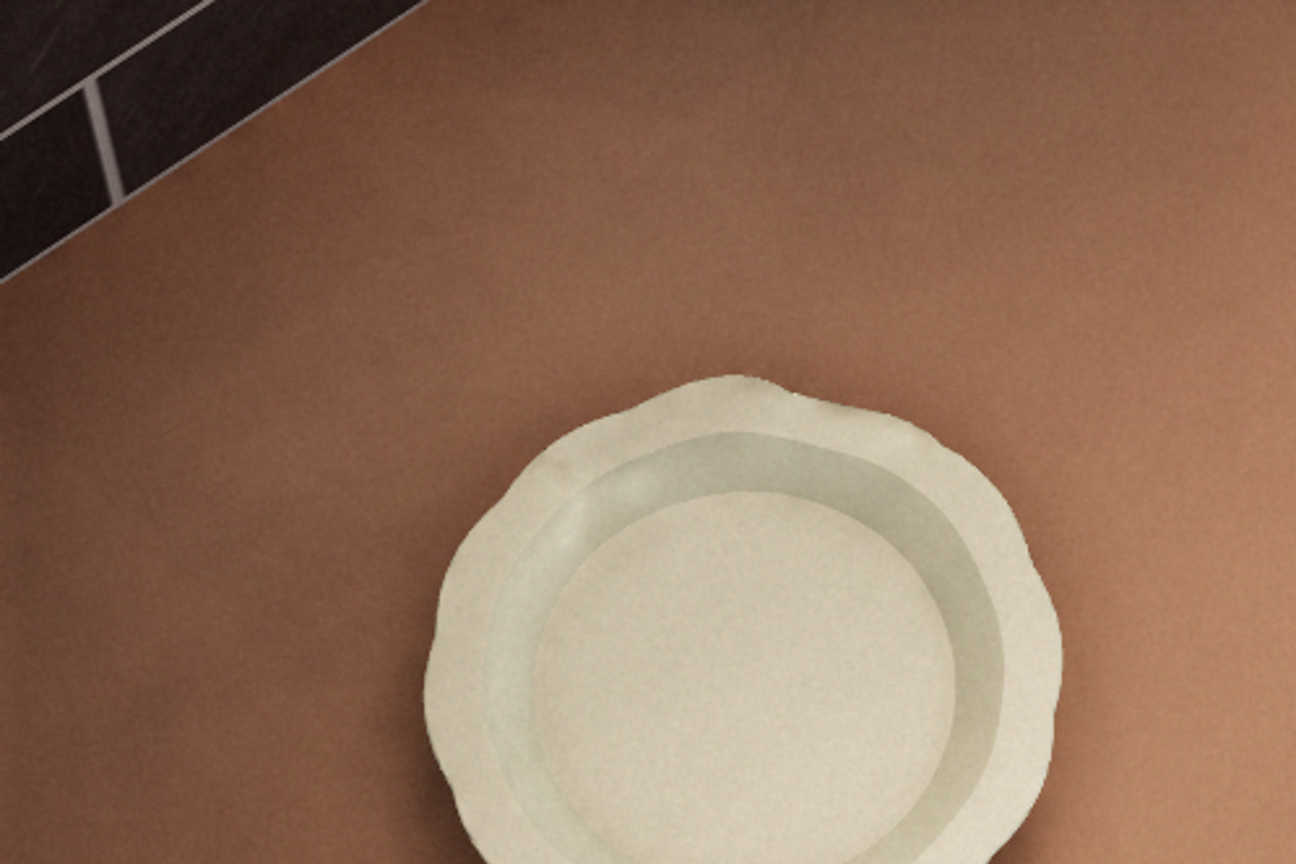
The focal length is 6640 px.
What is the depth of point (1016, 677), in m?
1.00
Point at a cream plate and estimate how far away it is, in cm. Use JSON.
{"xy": [750, 584], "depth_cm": 101.2}
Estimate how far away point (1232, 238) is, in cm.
106.3
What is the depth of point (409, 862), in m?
1.02
